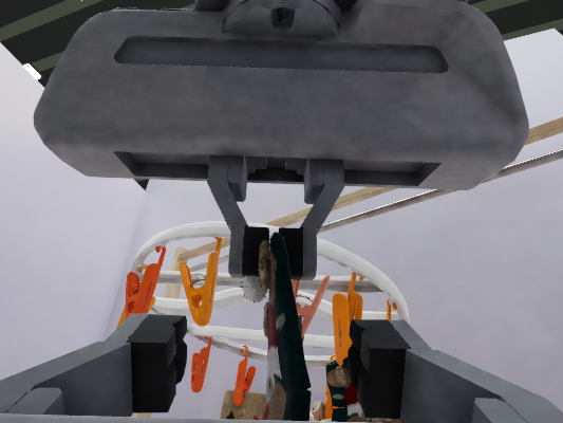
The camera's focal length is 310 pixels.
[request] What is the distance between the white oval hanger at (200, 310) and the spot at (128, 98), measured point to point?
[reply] 16.7 cm
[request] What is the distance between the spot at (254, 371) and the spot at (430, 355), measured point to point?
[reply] 49.4 cm
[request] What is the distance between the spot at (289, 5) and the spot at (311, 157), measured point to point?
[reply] 6.3 cm
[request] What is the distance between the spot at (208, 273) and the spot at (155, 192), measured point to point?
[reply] 79.3 cm
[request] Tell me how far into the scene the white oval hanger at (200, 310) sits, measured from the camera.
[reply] 23.7 cm
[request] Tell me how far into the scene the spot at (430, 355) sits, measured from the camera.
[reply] 6.9 cm
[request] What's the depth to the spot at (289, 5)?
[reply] 12.7 cm
